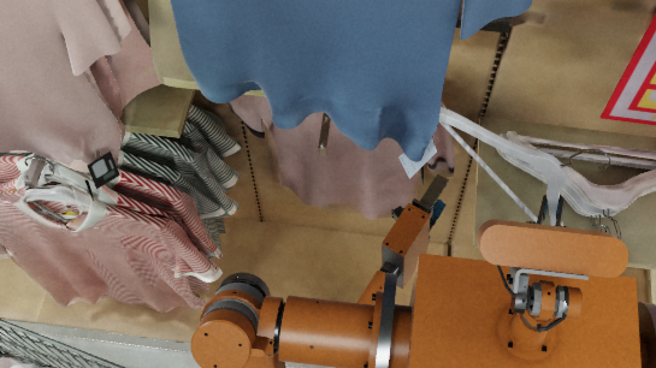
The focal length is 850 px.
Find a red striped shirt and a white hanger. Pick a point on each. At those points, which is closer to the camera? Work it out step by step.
Red striped shirt: at (155, 257), depth ≈ 195.5 cm
White hanger: at (550, 165), depth ≈ 155.6 cm
Depths: 155.6 < 195.5
Closer: white hanger
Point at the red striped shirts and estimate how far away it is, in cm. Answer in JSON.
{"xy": [19, 230], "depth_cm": 189.0}
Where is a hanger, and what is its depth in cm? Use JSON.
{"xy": [591, 191], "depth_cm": 181.4}
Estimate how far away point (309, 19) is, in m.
1.110
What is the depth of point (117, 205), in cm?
180.2
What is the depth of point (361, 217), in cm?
254.6
